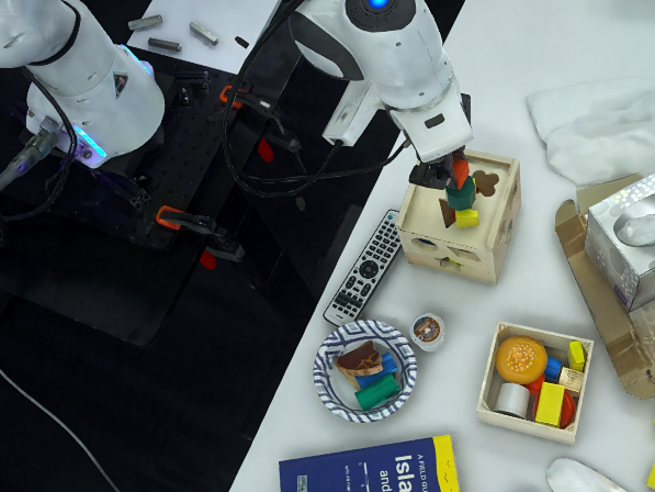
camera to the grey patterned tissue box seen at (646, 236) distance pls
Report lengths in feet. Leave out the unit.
3.7
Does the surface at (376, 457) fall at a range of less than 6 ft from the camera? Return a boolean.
true
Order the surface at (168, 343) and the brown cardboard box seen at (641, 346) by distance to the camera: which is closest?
brown cardboard box seen at (641, 346)
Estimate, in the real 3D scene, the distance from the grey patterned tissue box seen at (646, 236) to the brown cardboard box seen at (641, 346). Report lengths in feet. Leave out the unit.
0.6
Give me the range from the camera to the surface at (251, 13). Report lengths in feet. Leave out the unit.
4.7
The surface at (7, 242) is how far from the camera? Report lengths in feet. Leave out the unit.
4.3
